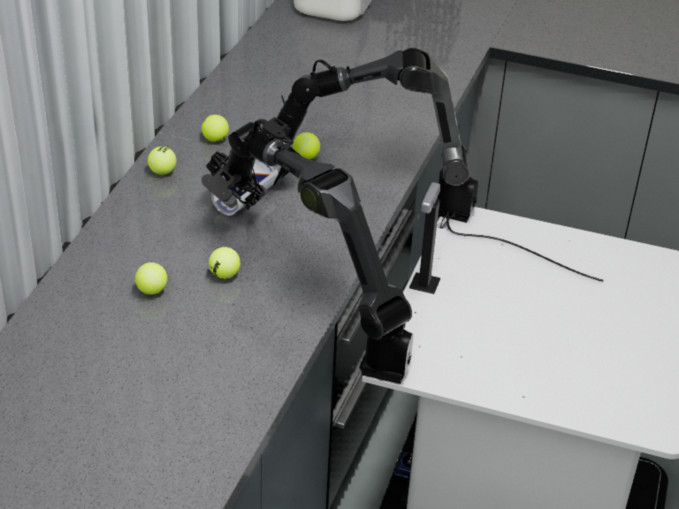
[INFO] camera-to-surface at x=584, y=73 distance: 11 ft.
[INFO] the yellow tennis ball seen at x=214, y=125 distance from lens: 10 ft.
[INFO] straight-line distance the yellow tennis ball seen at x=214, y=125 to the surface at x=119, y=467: 4 ft.
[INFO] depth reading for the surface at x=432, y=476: 9 ft.
